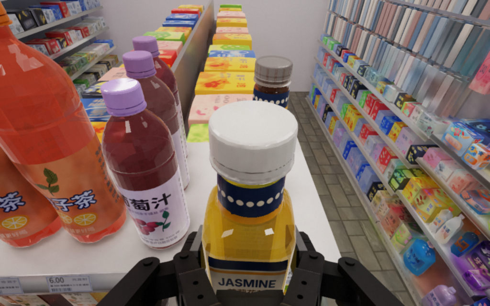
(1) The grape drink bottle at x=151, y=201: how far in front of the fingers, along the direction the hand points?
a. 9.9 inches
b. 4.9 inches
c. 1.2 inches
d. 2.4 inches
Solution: d
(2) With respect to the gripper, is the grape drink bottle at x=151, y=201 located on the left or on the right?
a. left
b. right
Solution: a
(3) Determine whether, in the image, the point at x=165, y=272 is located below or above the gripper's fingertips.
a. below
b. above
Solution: a
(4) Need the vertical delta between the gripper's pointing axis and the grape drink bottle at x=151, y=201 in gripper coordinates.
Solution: Up by 0.2 inches.
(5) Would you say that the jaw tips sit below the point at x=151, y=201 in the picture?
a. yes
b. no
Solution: a
